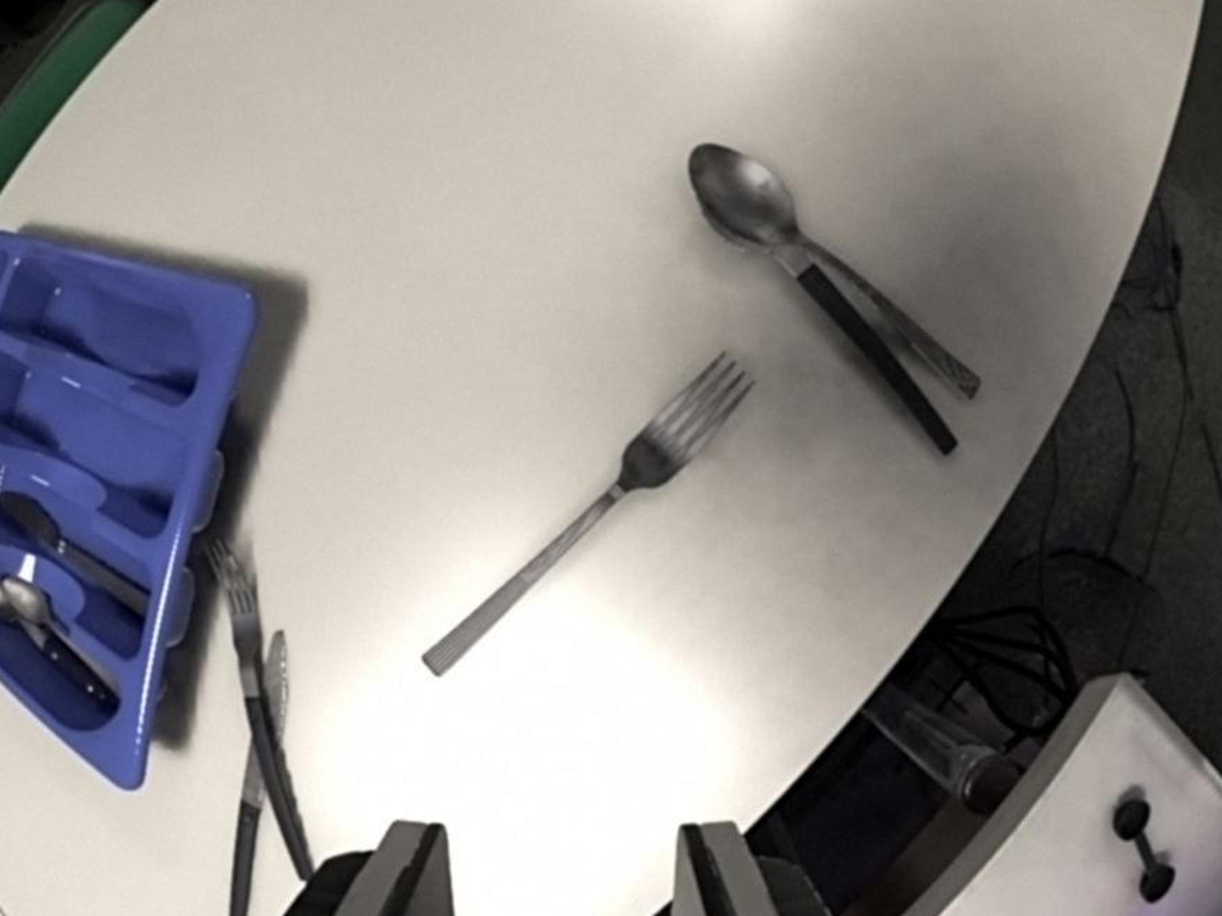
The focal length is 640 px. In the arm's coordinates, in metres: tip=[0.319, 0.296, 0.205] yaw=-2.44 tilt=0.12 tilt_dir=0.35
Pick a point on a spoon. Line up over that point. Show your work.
Spoon: at (917, 399)
Spot straight below the gripper: (629, 638)
Error right in the picture ≈ 0.139 m
Error up in the picture ≈ 0.105 m
Picture right, in the arm's axes = (cos(yaw), sin(yaw)) = (cos(-2.44), sin(-2.44)) = (-0.764, -0.645)
Picture up, in the arm's axes = (-sin(yaw), cos(yaw)) = (0.645, -0.764)
Move = error right * picture right + error up * picture up = 0.139 * (-0.764, -0.645) + 0.105 * (0.645, -0.764) = (-0.038, -0.170) m
Goal = tip + move = (0.319, 0.296) + (-0.038, -0.170) = (0.281, 0.126) m
Distance to move = sqrt((-0.038)^2 + (-0.170)^2) = 0.174 m
Lined up before the move (within 0.02 m)? 0.174 >= 0.02, so no
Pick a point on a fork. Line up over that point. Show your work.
Fork: at (646, 460)
Spot straight below the gripper: (629, 638)
Error right in the picture ≈ 0.009 m
Error up in the picture ≈ 0.080 m
Picture right, in the arm's axes = (cos(yaw), sin(yaw)) = (cos(-2.44), sin(-2.44)) = (-0.764, -0.645)
Picture up, in the arm's axes = (-sin(yaw), cos(yaw)) = (0.645, -0.764)
Move = error right * picture right + error up * picture up = 0.009 * (-0.764, -0.645) + 0.080 * (0.645, -0.764) = (0.045, -0.067) m
Goal = tip + move = (0.319, 0.296) + (0.045, -0.067) = (0.364, 0.229) m
Distance to move = sqrt(0.045^2 + (-0.067)^2) = 0.081 m
Lined up before the move (within 0.02 m)? 0.081 >= 0.02, so no
